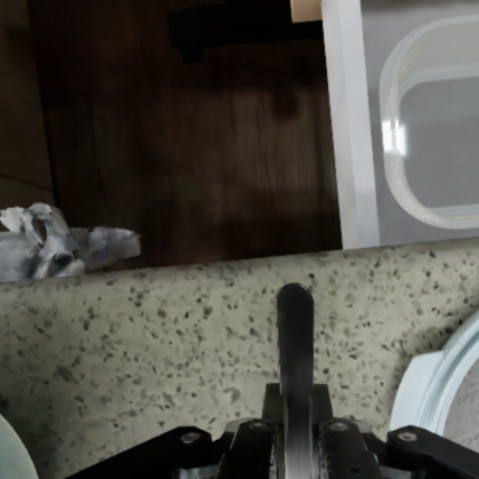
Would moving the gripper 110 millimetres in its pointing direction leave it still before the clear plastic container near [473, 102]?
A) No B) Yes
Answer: B
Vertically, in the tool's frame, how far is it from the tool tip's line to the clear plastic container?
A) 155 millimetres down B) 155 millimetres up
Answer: B
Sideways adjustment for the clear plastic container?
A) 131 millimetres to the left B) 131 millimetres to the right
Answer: B
